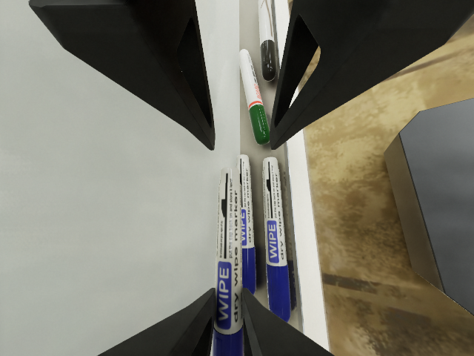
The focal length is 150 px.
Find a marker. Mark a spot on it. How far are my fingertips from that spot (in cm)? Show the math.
Where the fingertips would meet: at (229, 298), depth ≈ 9.5 cm
Marker: at (229, 203), depth ≈ 9.9 cm
Forward = object depth - fingertip depth = 9.9 - 9.5 = 0.4 cm
Right of the fingertips ≈ 0.0 cm
Down from the fingertips ≈ -6.0 cm
Total distance = √(forward² + right² + down²) = √(0.4² + 0.0² + (-6.0)²) = 6.0 cm
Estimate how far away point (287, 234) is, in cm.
14.0
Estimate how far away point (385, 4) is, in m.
0.027
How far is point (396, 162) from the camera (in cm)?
56.7
